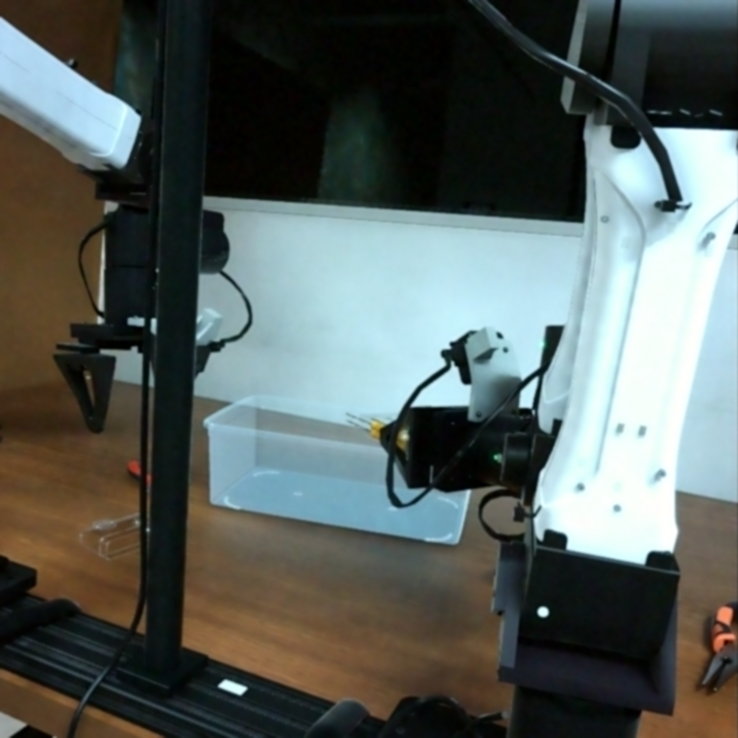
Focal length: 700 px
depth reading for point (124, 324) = 0.65 m
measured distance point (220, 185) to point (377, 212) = 0.36 m
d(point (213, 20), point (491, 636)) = 1.21 m
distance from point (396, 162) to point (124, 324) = 0.70 m
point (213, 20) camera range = 1.32 m
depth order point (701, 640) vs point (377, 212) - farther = Point (377, 212)
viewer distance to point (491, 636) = 0.59 m
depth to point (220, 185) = 1.35 m
